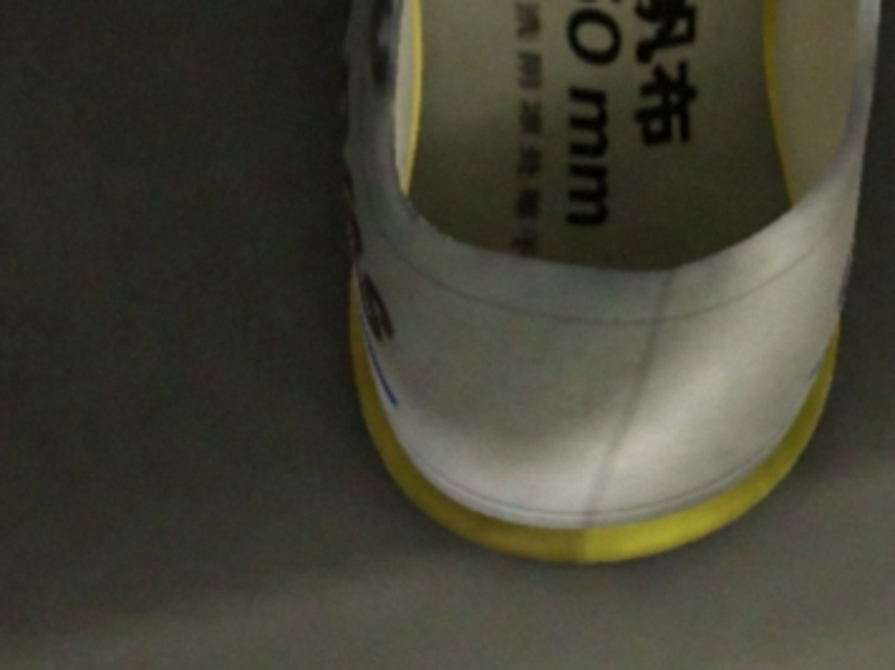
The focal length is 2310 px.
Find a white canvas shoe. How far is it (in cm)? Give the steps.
Pixel: (666, 303)
Edge pixels: (343, 132), (867, 132)
Span in pixels = 867 − 343 = 524 px
Physical span ≈ 6.6 cm
Distance from the camera = focal length × physical span ÷ span in pixels = 2310 × 6.6 ÷ 524 = 29.1 cm
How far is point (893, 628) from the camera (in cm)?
31.3
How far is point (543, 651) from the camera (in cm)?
30.9
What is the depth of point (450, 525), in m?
0.310
